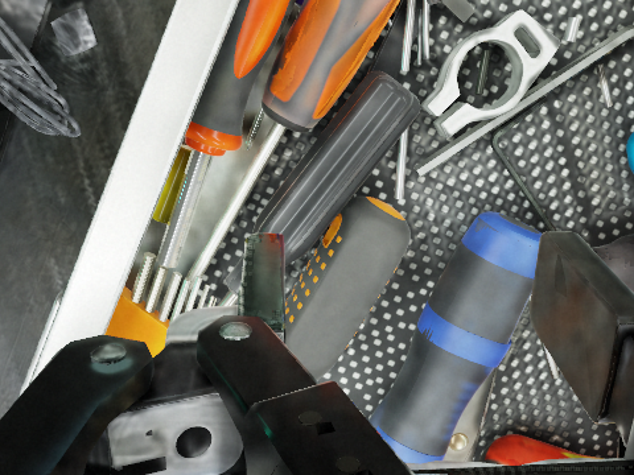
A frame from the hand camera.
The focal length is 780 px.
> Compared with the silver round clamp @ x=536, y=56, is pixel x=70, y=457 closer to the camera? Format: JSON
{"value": true}
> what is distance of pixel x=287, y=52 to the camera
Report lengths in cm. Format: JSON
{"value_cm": 27.9}
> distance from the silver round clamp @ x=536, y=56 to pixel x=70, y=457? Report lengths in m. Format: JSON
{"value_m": 0.250}
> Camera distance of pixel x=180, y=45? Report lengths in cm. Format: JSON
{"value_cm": 24.6}
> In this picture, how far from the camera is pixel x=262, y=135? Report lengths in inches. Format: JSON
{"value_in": 12.3}
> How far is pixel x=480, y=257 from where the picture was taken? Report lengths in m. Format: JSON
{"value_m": 0.300}
